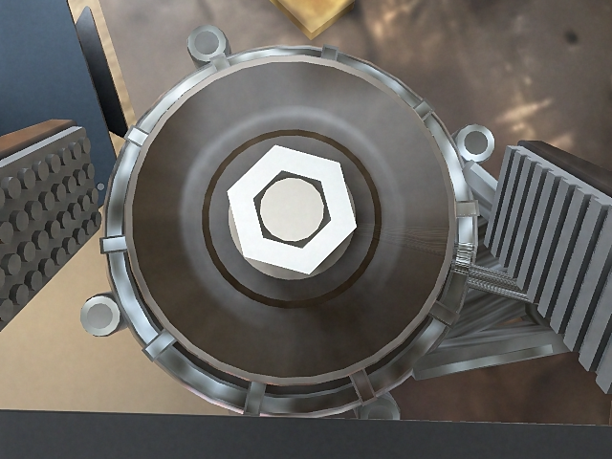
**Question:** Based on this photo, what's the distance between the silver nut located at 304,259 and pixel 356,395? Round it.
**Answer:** 7cm.

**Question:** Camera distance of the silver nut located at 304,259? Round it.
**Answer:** 8cm.

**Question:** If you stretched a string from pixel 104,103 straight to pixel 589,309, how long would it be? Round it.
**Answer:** 90cm.

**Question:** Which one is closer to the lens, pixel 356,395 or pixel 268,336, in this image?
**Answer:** Pixel 268,336.

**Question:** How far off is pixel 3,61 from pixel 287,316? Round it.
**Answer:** 81cm.

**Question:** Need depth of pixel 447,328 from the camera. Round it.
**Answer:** 14cm.

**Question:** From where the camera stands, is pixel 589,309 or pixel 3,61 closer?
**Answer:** Pixel 589,309.

